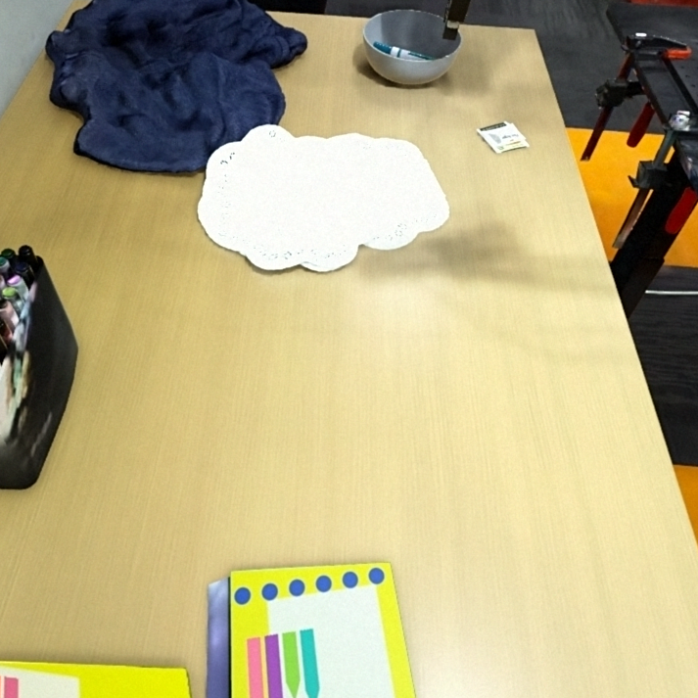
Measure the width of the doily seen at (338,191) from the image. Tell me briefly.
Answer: Maybe 252 mm.
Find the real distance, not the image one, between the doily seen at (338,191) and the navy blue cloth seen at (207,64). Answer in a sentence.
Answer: I'd say 291 mm.
